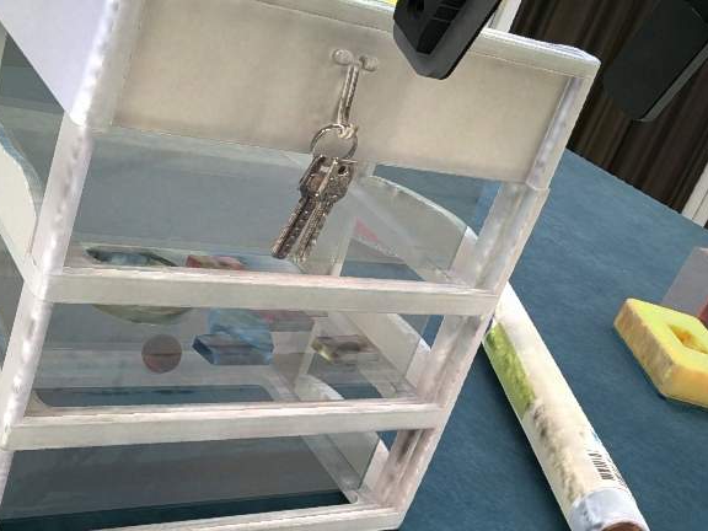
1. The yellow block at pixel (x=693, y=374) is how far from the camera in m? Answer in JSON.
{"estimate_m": 0.781}
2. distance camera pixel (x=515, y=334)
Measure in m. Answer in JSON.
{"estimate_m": 0.711}
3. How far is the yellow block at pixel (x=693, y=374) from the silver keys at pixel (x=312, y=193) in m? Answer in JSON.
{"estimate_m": 0.478}
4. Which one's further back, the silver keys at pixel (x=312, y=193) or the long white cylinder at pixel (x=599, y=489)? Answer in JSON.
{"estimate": "long white cylinder"}
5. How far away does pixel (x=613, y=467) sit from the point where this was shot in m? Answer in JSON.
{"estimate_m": 0.588}
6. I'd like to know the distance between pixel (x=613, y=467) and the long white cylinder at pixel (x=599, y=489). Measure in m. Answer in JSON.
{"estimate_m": 0.026}
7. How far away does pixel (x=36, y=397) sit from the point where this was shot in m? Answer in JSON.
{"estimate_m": 0.404}
